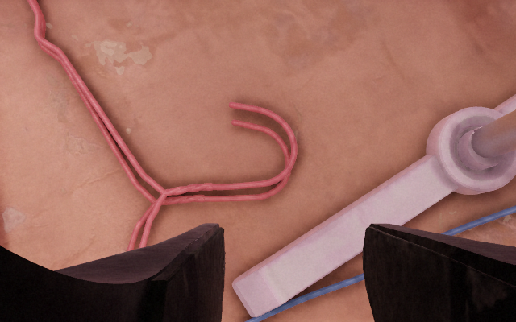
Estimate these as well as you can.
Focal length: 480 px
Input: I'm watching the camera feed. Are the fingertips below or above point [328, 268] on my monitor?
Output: Above
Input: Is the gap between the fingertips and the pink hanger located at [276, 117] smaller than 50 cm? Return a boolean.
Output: True
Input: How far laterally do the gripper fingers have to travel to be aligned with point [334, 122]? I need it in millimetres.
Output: right 48
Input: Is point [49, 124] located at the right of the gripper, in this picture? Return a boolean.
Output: False
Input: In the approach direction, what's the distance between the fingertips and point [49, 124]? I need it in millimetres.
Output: 221
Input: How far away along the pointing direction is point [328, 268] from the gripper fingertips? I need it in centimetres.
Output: 12.8
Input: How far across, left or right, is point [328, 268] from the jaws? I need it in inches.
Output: right 1.5
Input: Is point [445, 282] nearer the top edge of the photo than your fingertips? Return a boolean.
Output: False
